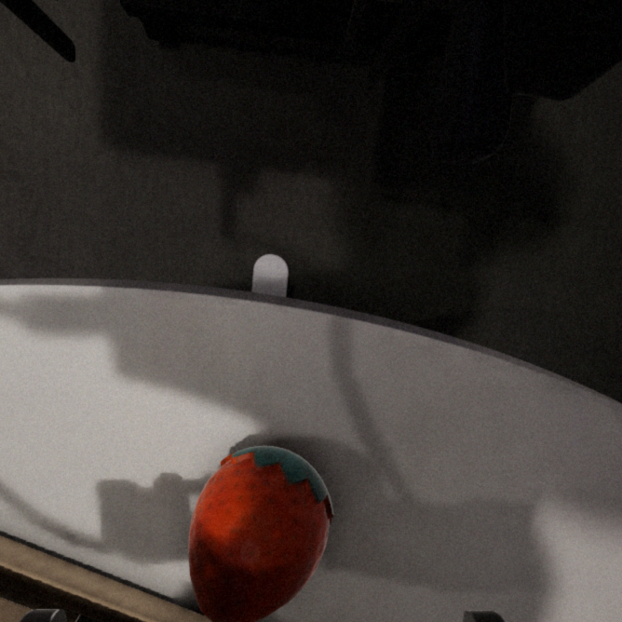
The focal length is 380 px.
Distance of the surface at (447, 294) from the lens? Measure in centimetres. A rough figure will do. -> It's about 90 centimetres away.
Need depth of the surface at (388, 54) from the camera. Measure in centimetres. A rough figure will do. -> It's about 25 centimetres away.
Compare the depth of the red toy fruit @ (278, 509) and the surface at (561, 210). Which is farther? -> The more distant is the surface at (561, 210).
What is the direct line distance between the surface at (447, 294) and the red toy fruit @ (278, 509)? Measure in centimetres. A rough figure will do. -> Close to 86 centimetres.
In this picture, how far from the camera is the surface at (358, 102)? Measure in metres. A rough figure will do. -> Approximately 0.82 metres.
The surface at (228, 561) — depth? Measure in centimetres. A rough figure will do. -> 10 centimetres.
